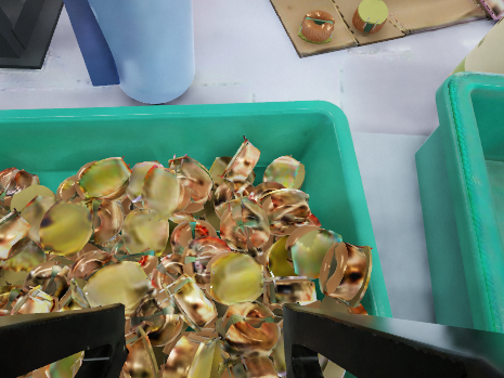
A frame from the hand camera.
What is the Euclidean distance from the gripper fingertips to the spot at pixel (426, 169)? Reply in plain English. Distance is 22.6 cm.
